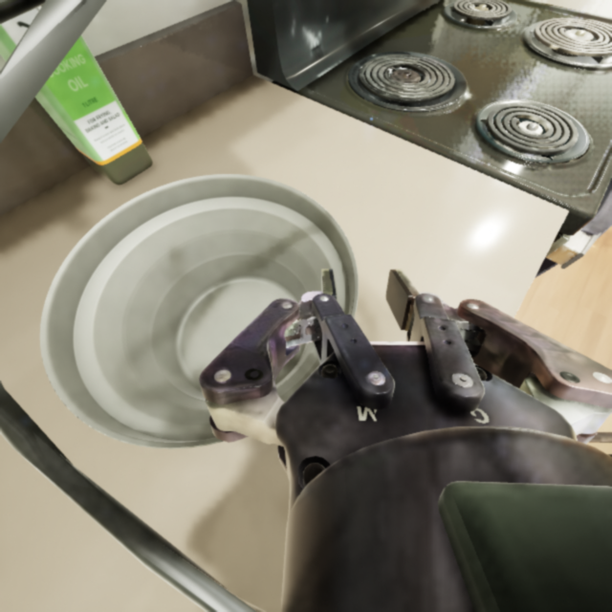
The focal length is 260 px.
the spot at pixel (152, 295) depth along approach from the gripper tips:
61 mm
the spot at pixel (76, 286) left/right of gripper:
left
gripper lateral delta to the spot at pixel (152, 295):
186 mm left
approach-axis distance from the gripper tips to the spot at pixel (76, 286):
18 mm
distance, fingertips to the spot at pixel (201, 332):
196 mm
